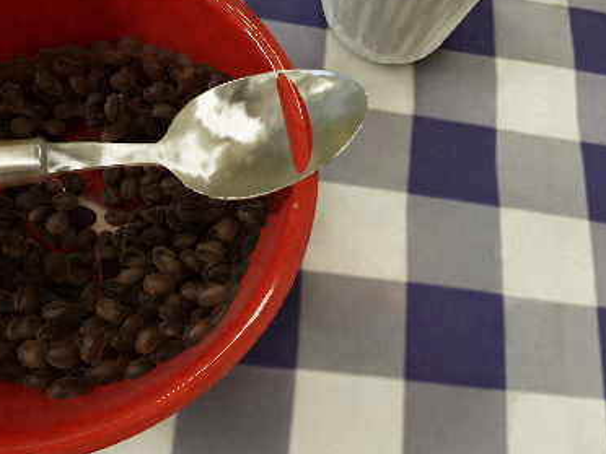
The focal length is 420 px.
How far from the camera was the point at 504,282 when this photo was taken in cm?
18.9

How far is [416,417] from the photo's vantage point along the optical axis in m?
0.168

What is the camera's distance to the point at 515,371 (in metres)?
0.179

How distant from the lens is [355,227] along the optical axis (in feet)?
0.609

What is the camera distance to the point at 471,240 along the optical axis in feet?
0.631

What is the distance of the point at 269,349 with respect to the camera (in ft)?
0.545

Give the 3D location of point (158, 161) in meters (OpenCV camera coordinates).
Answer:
(-0.045, -0.020, 0.130)

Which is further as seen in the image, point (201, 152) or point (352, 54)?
point (352, 54)

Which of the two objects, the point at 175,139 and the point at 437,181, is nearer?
the point at 175,139

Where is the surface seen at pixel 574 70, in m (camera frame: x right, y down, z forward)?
(0.140, -0.081, 0.227)

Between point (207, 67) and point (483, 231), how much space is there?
0.138m

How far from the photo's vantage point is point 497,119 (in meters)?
0.212

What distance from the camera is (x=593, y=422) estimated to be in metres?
0.178

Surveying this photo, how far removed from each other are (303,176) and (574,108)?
0.565 ft

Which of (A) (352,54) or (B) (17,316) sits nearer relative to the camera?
(B) (17,316)

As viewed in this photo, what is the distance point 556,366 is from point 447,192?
0.285 feet

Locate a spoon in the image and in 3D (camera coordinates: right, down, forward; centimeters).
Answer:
(241, 152), at (-2.0, -2.4, 13.6)

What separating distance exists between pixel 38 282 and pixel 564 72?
26.3 cm
